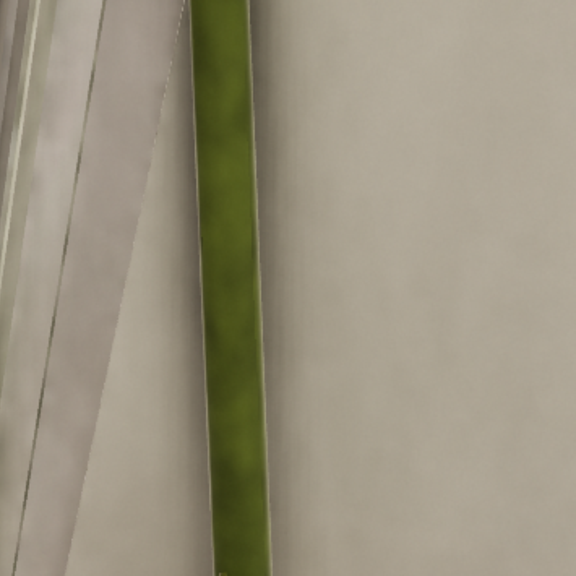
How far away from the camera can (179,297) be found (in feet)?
0.548

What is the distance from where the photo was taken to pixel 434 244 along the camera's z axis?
0.157 meters

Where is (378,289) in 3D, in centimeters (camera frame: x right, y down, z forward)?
(1.0, 0.0, 16.1)

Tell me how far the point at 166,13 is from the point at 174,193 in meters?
0.025

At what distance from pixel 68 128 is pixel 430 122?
61 mm

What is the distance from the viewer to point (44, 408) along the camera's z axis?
204 mm

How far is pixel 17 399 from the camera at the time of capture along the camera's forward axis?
216 millimetres

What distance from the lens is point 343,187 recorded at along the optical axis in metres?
0.156

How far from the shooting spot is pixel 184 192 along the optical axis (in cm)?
16.0

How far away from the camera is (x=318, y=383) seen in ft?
0.554

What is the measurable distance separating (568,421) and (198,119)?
0.056m

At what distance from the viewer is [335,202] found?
157mm

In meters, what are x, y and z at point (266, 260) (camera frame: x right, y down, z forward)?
(-0.002, -0.003, 0.162)

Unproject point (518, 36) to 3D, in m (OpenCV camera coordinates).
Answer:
(0.024, -0.026, 0.143)

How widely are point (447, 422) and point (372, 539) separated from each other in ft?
0.066

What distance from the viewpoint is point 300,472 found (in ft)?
0.576
